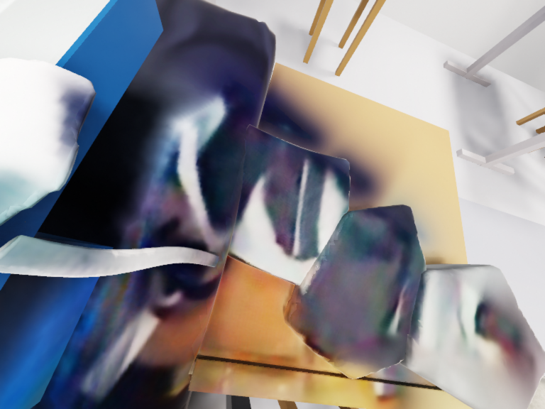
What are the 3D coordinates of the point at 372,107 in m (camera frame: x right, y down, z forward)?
(0.223, -0.217, 0.424)

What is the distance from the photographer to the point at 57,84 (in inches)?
2.40

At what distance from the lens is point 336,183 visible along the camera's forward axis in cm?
26.4

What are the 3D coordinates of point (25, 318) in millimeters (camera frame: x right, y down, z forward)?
(-131, 61, 101)

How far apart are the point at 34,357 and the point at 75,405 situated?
13.9cm

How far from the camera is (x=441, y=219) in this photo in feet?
1.233

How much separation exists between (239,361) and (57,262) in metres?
0.237

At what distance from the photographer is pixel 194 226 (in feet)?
0.634

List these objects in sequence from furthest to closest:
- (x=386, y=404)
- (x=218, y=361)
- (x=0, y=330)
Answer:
1. (x=386, y=404)
2. (x=218, y=361)
3. (x=0, y=330)

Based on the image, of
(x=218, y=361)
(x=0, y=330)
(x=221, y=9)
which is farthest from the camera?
(x=221, y=9)

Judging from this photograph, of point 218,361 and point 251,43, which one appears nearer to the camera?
point 218,361

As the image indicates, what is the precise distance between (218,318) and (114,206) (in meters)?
0.177

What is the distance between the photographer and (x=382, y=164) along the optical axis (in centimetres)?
38.2

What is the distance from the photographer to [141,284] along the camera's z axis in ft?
0.653

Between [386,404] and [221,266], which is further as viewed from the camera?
[386,404]

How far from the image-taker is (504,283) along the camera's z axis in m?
0.263

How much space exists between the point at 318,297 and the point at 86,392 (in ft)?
0.839

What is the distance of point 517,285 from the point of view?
1.026 metres

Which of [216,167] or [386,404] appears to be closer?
[216,167]

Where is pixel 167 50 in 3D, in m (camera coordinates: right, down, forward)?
(-0.135, -0.197, 0.243)

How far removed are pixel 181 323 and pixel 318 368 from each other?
188 mm

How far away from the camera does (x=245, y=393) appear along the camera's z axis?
21.7 cm

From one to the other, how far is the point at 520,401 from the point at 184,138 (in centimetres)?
51.2
